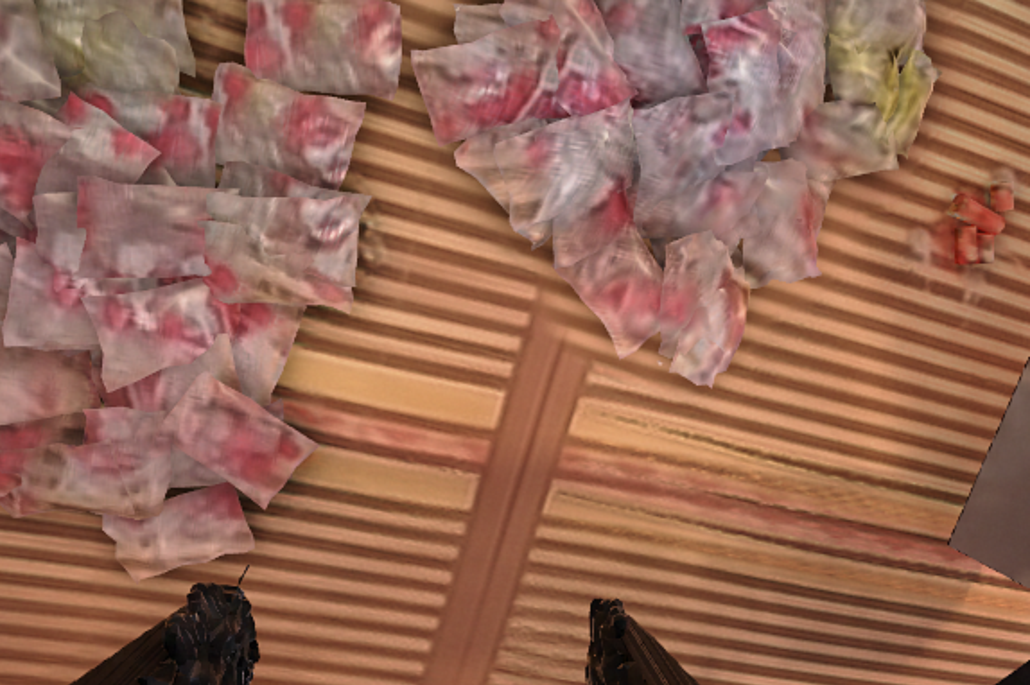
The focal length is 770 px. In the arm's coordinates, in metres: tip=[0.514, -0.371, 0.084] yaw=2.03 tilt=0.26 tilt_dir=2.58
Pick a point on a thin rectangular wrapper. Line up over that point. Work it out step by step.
Thin rectangular wrapper: pixel (158, 329)
Going straight down, the gripper lands at: (339, 310)
Gap right in the picture ≈ -0.053 m
Gap up in the picture ≈ -0.001 m
Picture right, in the arm's axes = (cos(yaw), sin(yaw)) = (cos(2.03), sin(2.03)) = (-0.443, 0.896)
Picture up, in the arm's axes = (-sin(yaw), cos(yaw)) = (-0.896, -0.443)
Move = gap right · picture right + gap up · picture up = -0.053 · (-0.443, 0.896) + (-0.001) · (-0.896, -0.443) = (0.024, -0.047) m
Target = tip + move = (0.514, -0.371) + (0.024, -0.047) = (0.538, -0.418) m
Distance to move = √(0.024² + (-0.047)²) = 0.053 m
Lined up before the move (within 0.02 m)? 0.053 ≥ 0.02, so no
